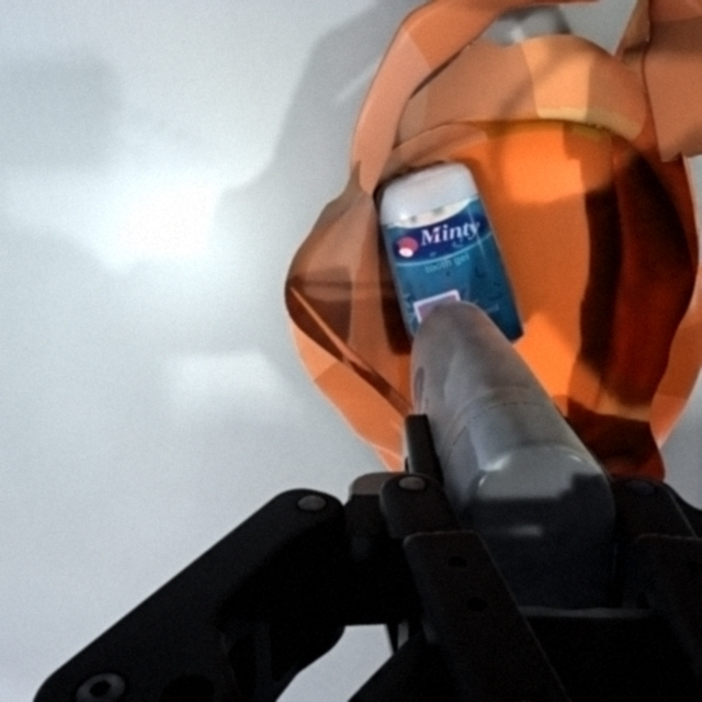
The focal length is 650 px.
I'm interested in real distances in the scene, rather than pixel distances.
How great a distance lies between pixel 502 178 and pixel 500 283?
0.06 metres

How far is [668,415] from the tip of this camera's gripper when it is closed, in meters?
0.20

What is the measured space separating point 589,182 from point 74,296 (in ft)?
0.92

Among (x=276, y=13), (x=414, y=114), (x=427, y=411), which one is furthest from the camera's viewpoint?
(x=276, y=13)

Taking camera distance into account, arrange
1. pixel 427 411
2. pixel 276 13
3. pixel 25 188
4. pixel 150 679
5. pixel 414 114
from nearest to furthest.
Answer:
1. pixel 150 679
2. pixel 427 411
3. pixel 414 114
4. pixel 276 13
5. pixel 25 188

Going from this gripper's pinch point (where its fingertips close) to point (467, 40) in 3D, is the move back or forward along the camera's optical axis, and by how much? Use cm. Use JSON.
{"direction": "forward", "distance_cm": 8.6}

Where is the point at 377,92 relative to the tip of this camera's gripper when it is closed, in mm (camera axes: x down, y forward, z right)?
(-127, 91, -23)

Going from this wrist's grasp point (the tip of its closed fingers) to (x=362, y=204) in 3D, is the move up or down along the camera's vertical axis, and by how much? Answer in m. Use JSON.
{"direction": "up", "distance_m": 0.088}

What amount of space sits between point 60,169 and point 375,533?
0.30 metres

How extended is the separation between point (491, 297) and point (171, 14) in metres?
0.21

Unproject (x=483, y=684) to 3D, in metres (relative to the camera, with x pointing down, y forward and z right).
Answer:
(0.036, 0.069, 0.014)

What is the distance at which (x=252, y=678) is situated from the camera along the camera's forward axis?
3.90 inches

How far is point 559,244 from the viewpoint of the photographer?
13.44 inches

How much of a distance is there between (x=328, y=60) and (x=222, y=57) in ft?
0.17

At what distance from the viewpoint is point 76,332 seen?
14.28 inches

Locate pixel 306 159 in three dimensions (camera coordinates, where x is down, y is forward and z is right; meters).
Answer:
(-0.098, 0.334, -0.023)

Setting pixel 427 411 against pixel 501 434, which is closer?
pixel 501 434

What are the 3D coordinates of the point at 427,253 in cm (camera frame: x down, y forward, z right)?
(-4.6, 30.8, 3.6)

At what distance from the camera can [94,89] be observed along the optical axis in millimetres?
327

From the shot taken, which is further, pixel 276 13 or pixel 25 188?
pixel 25 188

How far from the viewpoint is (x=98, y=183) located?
0.34 metres

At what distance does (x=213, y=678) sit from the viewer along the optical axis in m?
0.08

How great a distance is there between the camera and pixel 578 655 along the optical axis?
83 mm

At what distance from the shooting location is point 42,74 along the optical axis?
0.33 metres

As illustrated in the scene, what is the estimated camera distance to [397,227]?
0.30 metres

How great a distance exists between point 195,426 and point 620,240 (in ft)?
0.83

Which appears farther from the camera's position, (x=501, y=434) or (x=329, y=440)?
(x=329, y=440)
